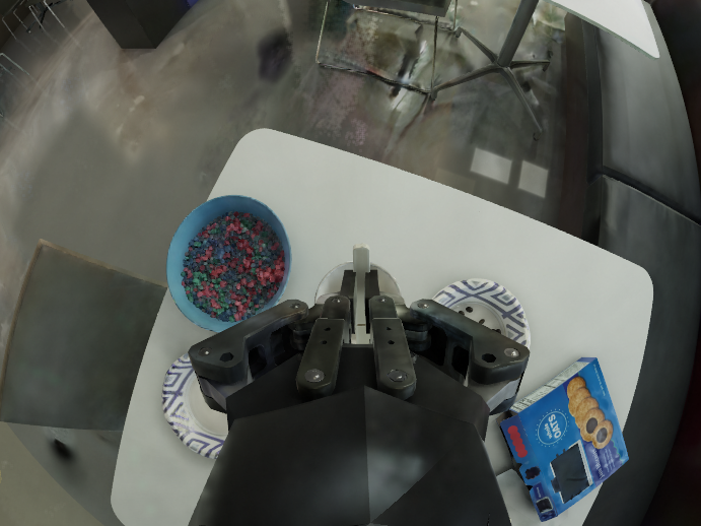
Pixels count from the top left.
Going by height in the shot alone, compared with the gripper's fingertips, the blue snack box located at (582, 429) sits lower.
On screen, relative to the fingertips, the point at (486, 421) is lower.
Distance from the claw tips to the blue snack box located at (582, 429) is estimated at 40.9 cm.
